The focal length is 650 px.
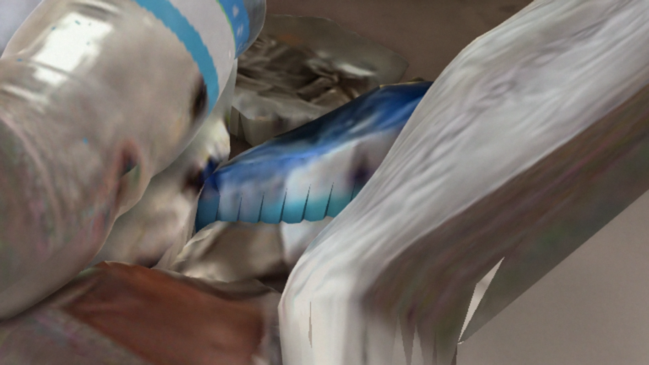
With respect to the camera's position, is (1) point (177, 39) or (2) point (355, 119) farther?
(2) point (355, 119)

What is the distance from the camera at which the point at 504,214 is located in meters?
0.153

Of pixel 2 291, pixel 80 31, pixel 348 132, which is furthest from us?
pixel 348 132

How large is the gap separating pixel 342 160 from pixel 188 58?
89mm

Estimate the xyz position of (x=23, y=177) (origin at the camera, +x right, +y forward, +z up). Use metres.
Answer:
(-0.102, 0.220, 0.002)

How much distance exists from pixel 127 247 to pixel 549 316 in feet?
0.622

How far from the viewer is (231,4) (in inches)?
12.85

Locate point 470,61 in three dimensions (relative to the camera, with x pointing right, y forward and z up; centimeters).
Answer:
(5.5, 24.5, 4.6)

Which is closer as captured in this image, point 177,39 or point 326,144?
point 177,39

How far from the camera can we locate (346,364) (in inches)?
7.53

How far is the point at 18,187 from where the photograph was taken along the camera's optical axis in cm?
21.8

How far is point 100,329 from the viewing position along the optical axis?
0.227m

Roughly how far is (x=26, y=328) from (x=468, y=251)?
155 millimetres

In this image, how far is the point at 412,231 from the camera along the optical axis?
0.591 ft

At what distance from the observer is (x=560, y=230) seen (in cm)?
13.6

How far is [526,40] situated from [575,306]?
12.4cm

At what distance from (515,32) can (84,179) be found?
0.551 feet

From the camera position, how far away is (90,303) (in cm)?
23.6

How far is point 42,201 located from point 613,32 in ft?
0.631

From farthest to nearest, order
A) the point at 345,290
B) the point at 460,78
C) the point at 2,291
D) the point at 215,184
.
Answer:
the point at 215,184 → the point at 460,78 → the point at 2,291 → the point at 345,290

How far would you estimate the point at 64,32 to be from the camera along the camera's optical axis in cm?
26.5

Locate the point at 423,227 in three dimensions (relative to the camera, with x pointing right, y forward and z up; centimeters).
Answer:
(2.7, 17.7, -1.2)
